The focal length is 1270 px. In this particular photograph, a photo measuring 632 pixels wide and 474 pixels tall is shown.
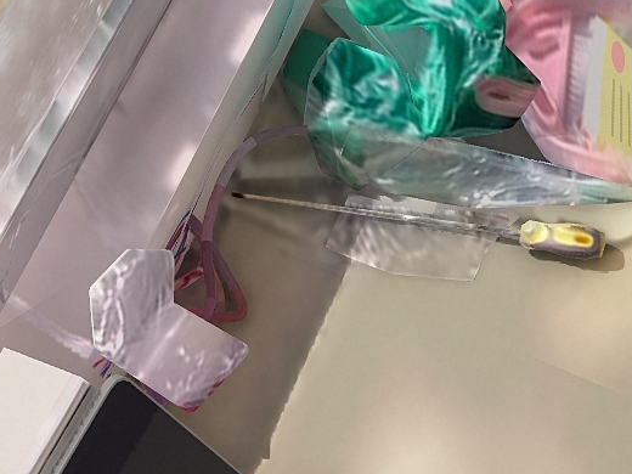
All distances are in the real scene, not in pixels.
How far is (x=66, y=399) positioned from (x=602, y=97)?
0.539 meters

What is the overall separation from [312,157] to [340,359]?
6.86 inches

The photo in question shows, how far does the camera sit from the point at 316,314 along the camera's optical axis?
1012 millimetres

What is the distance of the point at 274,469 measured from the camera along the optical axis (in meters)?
0.967

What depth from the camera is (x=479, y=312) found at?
1.017 m

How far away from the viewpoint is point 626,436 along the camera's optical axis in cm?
98.6

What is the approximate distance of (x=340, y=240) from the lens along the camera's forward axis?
103.1cm

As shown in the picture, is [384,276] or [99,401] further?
[384,276]

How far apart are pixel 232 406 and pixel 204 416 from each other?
0.074ft

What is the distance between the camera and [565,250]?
3.331 ft

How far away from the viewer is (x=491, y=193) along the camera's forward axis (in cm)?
101.5

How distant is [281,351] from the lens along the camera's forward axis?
3.281ft

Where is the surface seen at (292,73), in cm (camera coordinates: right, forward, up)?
(-2.0, 106.7, 13.7)

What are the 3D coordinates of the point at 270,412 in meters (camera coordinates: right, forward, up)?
(-0.035, 0.983, -0.136)

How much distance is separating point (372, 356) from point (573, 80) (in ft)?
0.931

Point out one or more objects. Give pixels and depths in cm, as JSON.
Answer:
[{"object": "clear plastic film", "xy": [401, 247], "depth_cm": 103.1}, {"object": "translucent bag", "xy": [150, 339], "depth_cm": 83.3}, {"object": "green plastic bag", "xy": [444, 57], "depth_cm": 96.1}]

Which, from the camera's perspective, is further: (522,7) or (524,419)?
(522,7)

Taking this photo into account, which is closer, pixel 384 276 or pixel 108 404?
pixel 108 404
